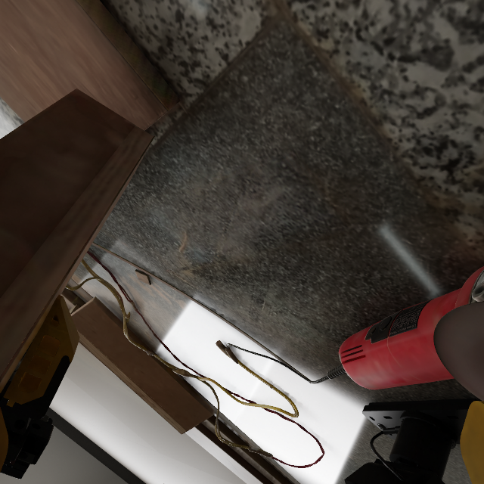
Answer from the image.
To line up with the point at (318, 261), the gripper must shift right.
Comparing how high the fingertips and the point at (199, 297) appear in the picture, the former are lower.
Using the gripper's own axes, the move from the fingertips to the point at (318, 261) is 90 millimetres to the right, 154 millimetres down and 360 millimetres forward.
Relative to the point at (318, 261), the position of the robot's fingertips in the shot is lower.
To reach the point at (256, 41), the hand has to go right.
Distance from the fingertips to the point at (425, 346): 330 millimetres.
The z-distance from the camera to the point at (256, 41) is 335 millimetres.
